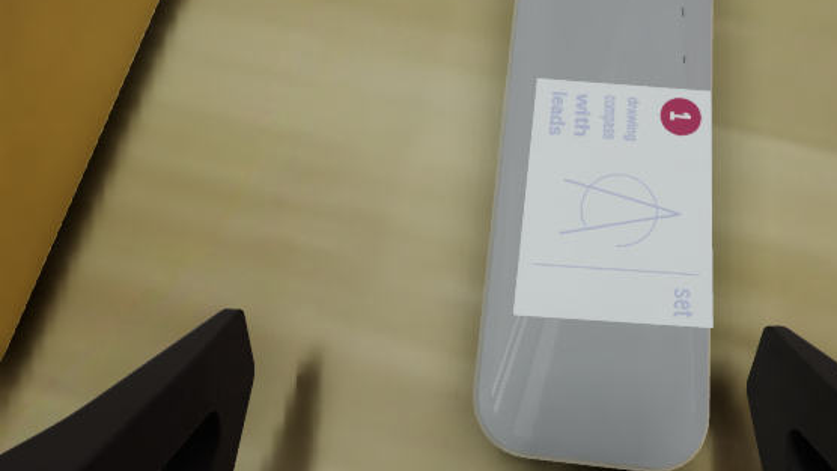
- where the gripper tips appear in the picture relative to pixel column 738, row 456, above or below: above
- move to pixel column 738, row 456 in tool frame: 1.9 in to the right, then 1.6 in down, then 0.4 in forward
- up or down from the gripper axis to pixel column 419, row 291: down
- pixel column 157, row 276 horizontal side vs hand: left
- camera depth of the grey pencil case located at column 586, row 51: 5.9 in
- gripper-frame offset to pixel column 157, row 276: 2.9 in to the left, then 0.7 in down, then 1.5 in forward
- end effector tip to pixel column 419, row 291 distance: 1.7 in
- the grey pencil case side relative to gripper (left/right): right
